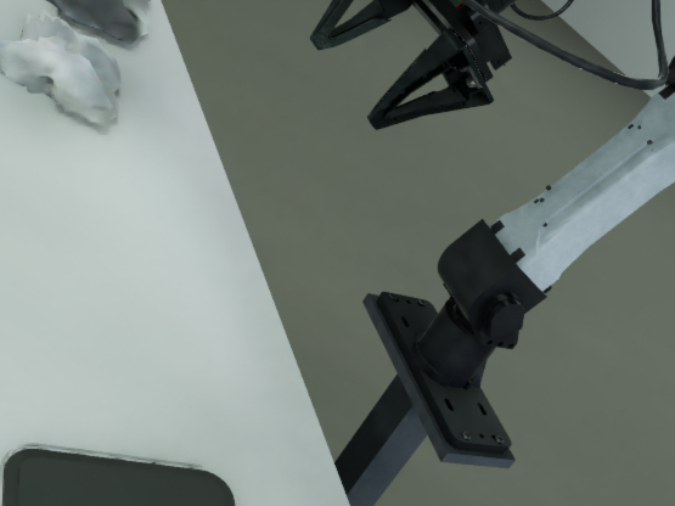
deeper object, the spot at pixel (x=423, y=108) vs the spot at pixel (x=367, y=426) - the spot at pixel (x=367, y=426)
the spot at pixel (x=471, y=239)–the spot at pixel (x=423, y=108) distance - 23.6 cm
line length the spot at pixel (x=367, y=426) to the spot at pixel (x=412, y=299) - 13.9 cm
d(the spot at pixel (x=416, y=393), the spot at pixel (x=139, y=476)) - 30.8 cm
